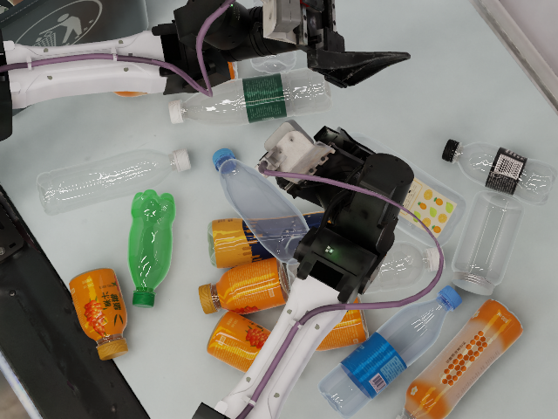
Relative to the camera, is the surface at (37, 95) farther off than the clear plastic bottle near (490, 165)? nope
So how far away from us is the blue plastic bottle near (425, 328) in this picture? The distance between the lens and the blue plastic bottle near (425, 328) is 1.97 m.
In this picture, how far from the camera is the orange plastic bottle near (98, 283)? The distance from the camera to the orange plastic bottle near (98, 283) is 2.00 m.
Depth estimate for the green plastic bottle near (153, 250), please. As far as I can tell, the green plastic bottle near (153, 250) is 2.01 m from the camera.
Please determine how far apart the green plastic bottle near (153, 250) and the blue plastic bottle near (425, 328) are. The estimated distance from the blue plastic bottle near (425, 328) to the green plastic bottle near (153, 250) is 0.38 m.
Tell me how far into the scene the surface at (230, 243) sits, measured from the camera. The surface at (230, 243) lies at roughly 2.01 m from the camera.
